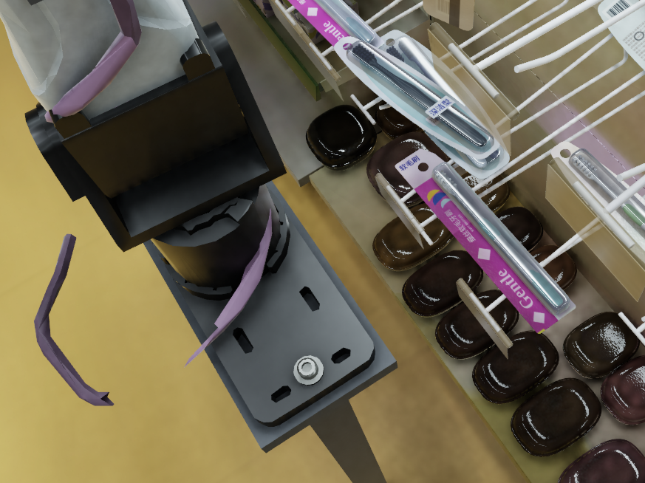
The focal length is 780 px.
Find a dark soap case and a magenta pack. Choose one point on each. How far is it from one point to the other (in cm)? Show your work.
Dark soap case: pixel (563, 399), depth ≈ 127.1 cm
Magenta pack: pixel (534, 303), depth ≈ 73.3 cm
Gap in the image plane ≈ 25.1 cm
Depth gap = 127.1 - 73.3 = 53.8 cm
Straight-line distance = √(gap in the image plane² + depth gap²) = √(25.1² + 53.8²) = 59.4 cm
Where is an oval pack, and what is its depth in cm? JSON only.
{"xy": [454, 131], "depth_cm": 79.1}
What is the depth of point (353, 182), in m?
1.539
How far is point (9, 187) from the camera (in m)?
1.760
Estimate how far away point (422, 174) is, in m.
0.801
